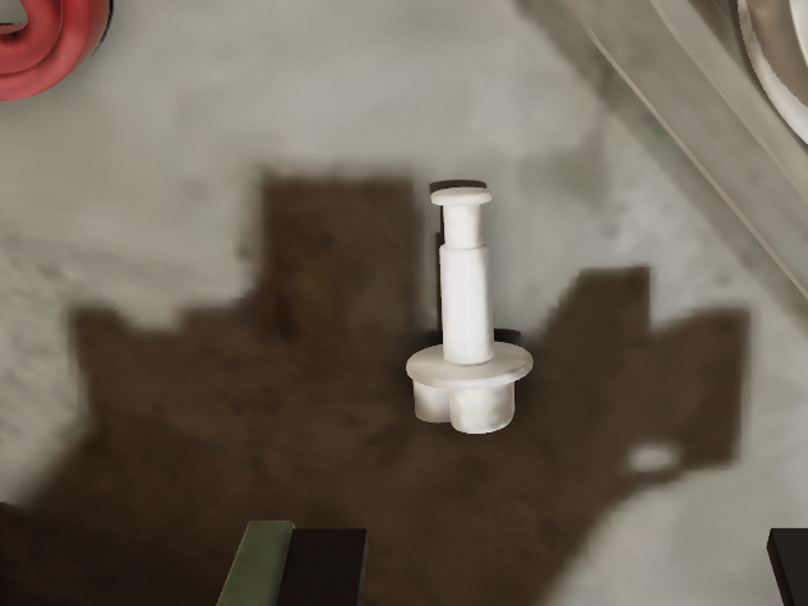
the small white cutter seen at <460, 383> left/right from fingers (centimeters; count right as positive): -1.3
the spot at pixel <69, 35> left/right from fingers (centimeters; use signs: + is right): -7.0
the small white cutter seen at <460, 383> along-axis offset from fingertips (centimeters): 5.2
